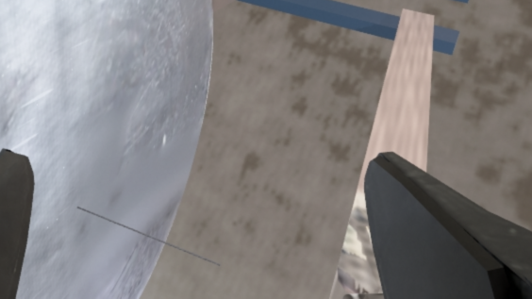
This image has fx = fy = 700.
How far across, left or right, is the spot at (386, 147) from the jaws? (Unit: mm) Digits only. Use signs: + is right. 141
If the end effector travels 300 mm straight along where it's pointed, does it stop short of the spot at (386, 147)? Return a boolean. False
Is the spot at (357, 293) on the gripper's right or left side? right
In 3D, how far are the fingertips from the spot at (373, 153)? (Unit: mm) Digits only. 361
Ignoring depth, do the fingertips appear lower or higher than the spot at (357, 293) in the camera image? Higher
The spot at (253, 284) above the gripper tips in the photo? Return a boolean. False
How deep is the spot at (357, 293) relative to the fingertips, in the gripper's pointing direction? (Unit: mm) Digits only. 49
